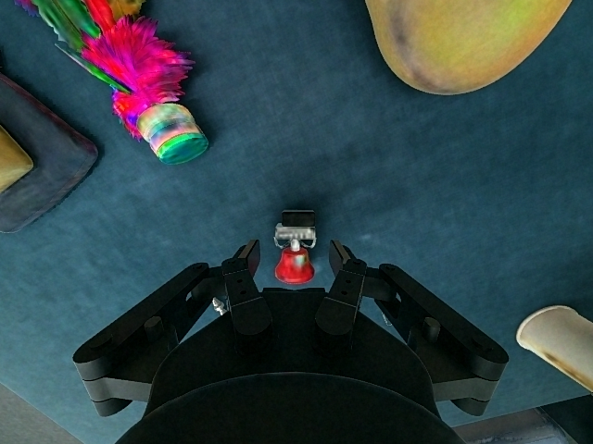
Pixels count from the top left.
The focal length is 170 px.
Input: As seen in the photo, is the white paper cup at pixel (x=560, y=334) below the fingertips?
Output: yes
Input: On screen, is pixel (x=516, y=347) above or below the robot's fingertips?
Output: below
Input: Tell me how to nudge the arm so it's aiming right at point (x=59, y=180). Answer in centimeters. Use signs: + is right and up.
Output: -20.8, +5.9
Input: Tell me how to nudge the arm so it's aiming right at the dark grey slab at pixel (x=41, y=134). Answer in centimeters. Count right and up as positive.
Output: -20.8, +9.6
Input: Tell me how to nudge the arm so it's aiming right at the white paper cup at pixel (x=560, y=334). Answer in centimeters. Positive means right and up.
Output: +29.7, -10.8
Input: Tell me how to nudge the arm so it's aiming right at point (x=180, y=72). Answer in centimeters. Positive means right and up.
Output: -8.1, +13.5
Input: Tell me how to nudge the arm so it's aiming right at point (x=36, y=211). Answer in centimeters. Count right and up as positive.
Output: -24.3, +3.1
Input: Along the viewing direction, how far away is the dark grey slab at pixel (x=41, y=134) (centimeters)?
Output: 14.1
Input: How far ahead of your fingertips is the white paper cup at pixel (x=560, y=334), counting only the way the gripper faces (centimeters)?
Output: 0.9
